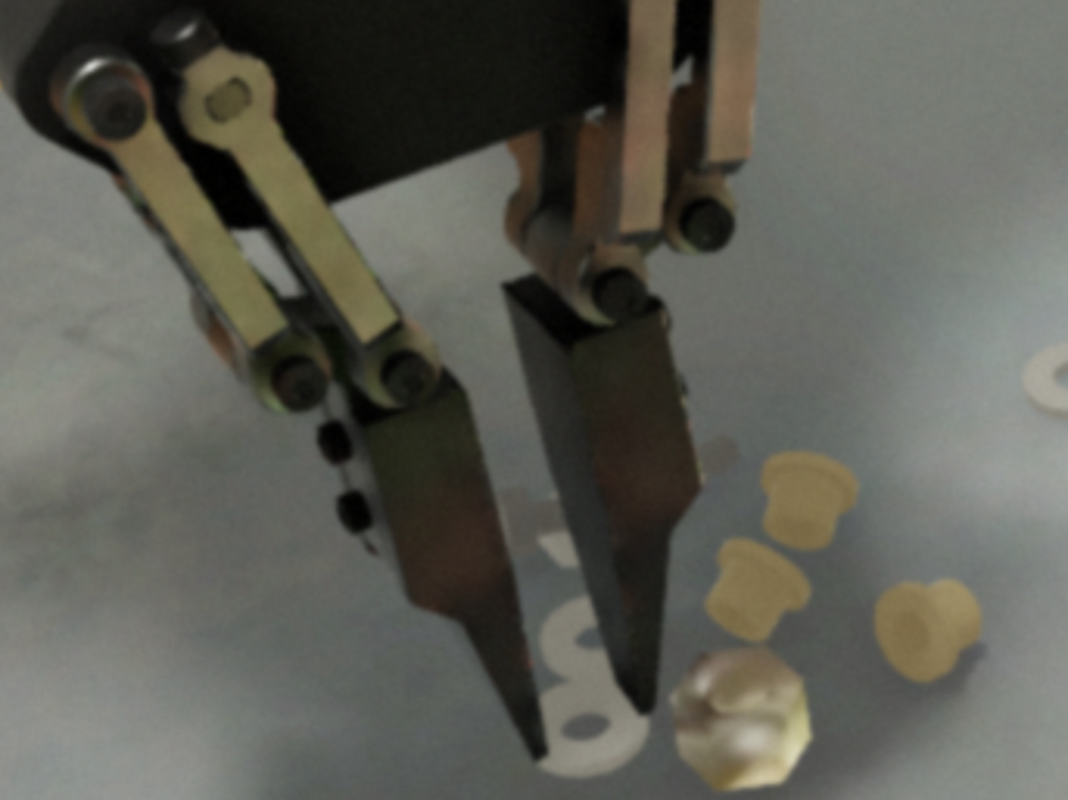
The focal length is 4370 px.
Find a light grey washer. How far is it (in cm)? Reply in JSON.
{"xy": [596, 751], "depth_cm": 55.2}
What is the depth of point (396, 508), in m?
0.519
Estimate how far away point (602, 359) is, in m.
0.524
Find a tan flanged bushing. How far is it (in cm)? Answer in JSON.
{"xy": [932, 621], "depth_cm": 59.5}
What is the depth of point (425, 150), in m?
0.499
